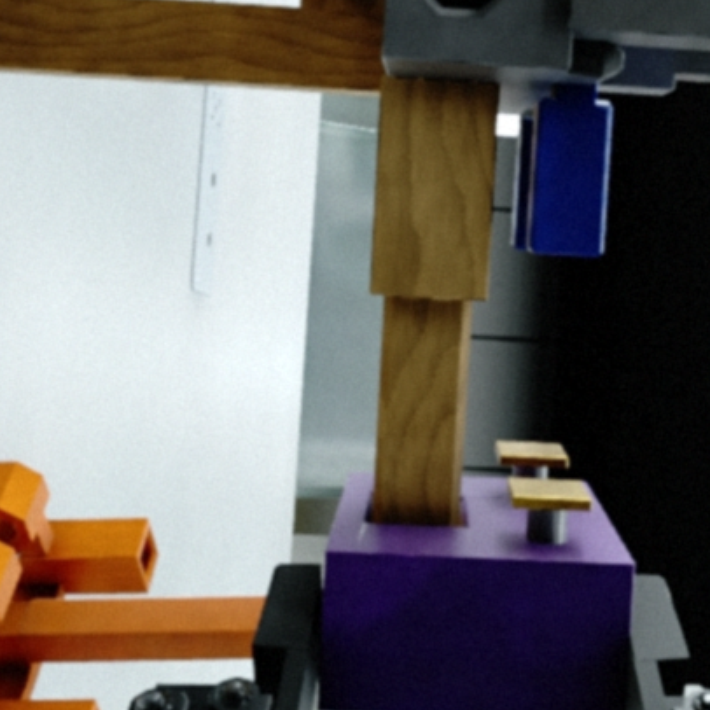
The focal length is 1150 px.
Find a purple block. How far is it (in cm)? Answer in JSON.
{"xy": [424, 595], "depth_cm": 16.6}
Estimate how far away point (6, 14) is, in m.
0.230
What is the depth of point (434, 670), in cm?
16.7
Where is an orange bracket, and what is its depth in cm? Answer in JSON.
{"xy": [11, 576], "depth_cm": 30.3}
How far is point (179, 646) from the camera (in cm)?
32.8
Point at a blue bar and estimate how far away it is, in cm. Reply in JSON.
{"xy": [565, 200], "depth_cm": 17.0}
